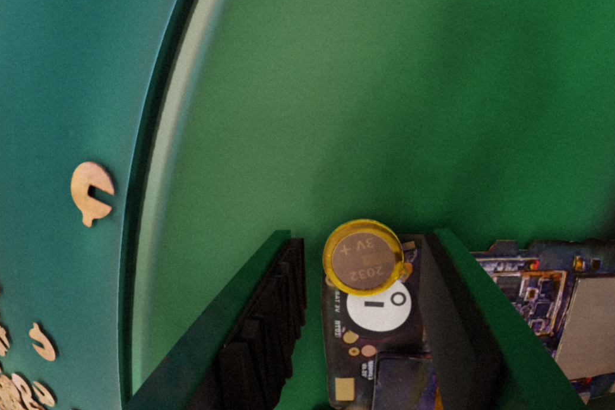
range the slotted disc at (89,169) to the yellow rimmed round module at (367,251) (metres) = 0.085
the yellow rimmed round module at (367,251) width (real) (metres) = 0.021
